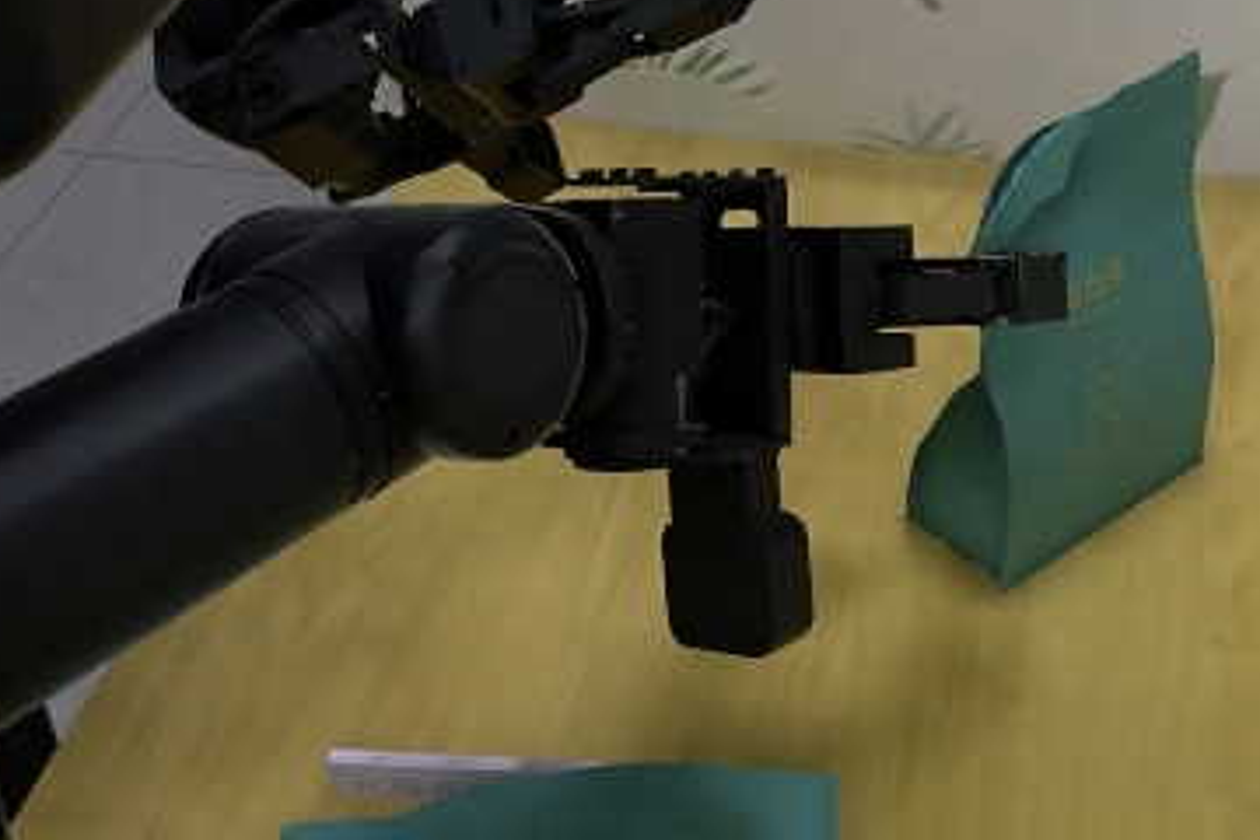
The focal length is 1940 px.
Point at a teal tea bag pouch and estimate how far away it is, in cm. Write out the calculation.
Pixel: (1132, 285)
Opposite edges: (1025, 580), (1164, 66)
Apparent size = sqrt((1164 - 1025)^2 + (580 - 66)^2) = 532 px
Physical size ≈ 25.8 cm
Depth = focal length * physical size / apparent size = 1940 * 25.8 / 532 = 94.1 cm
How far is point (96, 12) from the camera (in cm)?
55.0
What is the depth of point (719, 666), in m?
0.905
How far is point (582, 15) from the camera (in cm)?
93.2
